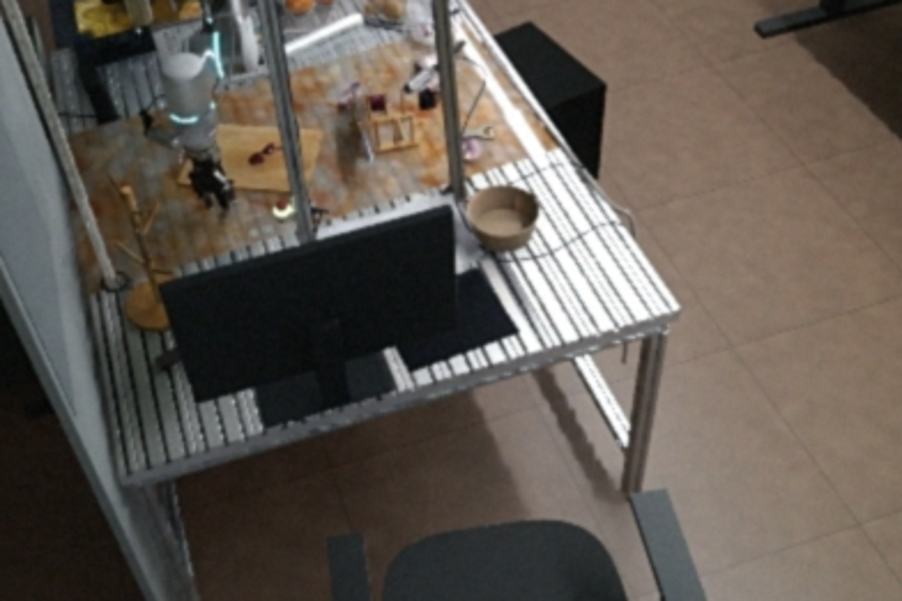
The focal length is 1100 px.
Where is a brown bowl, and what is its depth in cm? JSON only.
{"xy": [502, 224], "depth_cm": 252.5}
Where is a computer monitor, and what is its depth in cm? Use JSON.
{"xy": [233, 335], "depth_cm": 201.0}
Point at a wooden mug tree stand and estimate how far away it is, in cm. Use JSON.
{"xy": [155, 321], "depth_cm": 240.7}
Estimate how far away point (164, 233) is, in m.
2.627
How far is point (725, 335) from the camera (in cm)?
317.0
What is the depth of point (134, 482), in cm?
218.6
